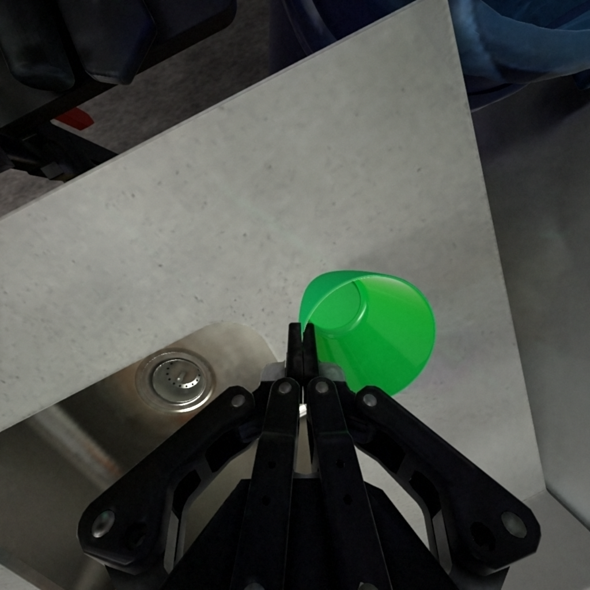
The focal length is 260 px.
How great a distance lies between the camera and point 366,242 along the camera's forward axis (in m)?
0.24

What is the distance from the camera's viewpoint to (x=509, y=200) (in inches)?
24.04

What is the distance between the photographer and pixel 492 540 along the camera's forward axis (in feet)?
0.23

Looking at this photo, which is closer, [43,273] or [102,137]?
[43,273]

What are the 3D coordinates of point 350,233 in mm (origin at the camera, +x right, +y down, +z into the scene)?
(51, -57, 241)

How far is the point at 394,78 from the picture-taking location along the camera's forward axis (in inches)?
8.26

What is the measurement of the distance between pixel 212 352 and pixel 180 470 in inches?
13.97

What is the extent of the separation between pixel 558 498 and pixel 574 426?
0.11 meters

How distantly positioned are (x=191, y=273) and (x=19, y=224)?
0.13 meters

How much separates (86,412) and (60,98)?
432 mm

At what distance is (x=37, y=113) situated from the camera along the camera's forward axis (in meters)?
0.20

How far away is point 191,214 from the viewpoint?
21.6 centimetres

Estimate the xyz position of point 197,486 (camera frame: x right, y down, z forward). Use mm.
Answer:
(-35, 69, 94)

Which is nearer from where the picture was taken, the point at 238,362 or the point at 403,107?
the point at 403,107

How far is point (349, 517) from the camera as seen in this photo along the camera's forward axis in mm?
68

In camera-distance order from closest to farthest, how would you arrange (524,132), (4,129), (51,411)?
(4,129), (51,411), (524,132)

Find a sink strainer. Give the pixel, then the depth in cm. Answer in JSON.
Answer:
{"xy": [181, 387], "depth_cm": 46.2}

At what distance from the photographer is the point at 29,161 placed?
0.675 feet
